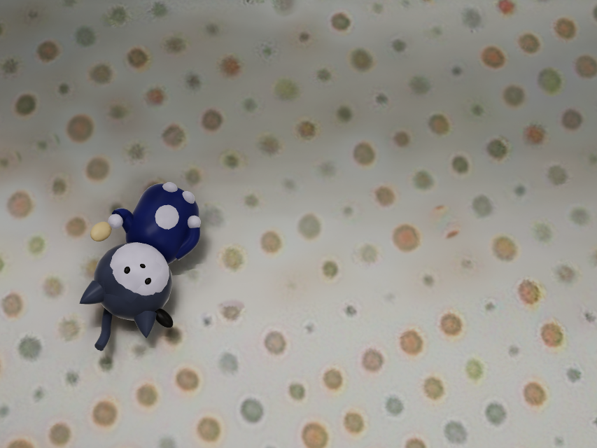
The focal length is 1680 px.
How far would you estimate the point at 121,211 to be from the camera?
574 millimetres

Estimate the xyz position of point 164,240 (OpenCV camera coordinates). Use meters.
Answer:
(-0.045, 0.006, 0.571)

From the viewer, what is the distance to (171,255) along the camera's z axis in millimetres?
575

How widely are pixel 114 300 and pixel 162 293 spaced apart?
1.6cm

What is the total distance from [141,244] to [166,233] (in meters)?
0.01

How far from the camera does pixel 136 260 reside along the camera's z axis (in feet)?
1.84

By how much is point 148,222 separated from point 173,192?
0.048 ft

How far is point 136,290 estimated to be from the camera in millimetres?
559

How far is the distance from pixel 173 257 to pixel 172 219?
0.53 inches

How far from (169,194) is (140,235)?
0.058 ft

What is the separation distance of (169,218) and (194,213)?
0.039 ft

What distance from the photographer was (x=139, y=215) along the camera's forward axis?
22.62 inches

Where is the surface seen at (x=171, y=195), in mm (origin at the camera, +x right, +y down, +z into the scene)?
(-44, -10, 578)

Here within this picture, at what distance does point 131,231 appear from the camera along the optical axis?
22.59 inches

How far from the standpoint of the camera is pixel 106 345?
563mm

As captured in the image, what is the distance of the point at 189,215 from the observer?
22.79 inches

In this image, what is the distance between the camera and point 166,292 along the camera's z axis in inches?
22.36

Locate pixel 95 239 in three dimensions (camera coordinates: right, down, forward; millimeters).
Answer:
(-69, 5, 569)
